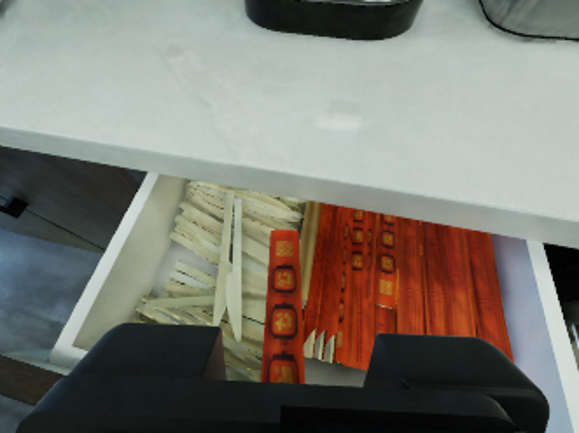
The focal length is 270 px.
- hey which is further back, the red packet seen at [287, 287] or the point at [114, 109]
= point at [114, 109]
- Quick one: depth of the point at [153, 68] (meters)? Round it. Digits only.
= 0.25
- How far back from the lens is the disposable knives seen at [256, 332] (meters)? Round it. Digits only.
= 0.29
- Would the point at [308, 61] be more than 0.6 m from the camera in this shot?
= Nope.
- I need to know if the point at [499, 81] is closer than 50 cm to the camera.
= Yep.
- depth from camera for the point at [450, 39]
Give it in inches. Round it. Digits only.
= 11
